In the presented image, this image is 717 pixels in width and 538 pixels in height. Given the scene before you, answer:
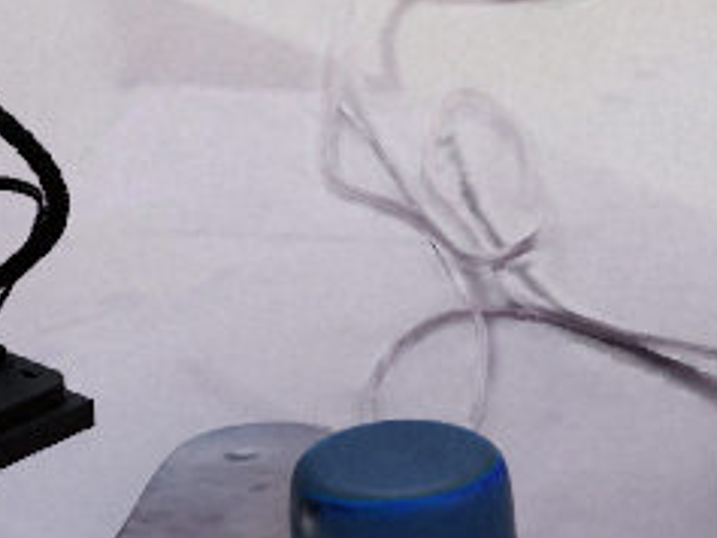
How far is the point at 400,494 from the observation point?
1.191 metres

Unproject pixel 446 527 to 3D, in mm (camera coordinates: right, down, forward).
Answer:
(22, 65, 1190)

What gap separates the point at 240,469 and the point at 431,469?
3.461ft

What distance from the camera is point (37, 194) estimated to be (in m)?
1.873

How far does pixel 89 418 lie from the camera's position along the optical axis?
190.9cm

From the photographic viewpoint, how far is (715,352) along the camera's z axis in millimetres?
2353

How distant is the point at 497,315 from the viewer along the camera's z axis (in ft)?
8.091

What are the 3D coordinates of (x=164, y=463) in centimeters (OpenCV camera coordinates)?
(-9.3, 9.4, 226.5)

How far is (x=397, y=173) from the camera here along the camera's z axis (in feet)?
8.663

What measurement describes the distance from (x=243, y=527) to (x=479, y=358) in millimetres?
262

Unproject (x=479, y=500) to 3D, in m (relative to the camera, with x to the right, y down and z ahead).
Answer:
(0.031, 0.059, 1.195)

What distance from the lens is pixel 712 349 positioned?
235.6 cm

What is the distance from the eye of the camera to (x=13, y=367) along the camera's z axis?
6.286ft

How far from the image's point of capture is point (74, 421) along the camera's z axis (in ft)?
6.242
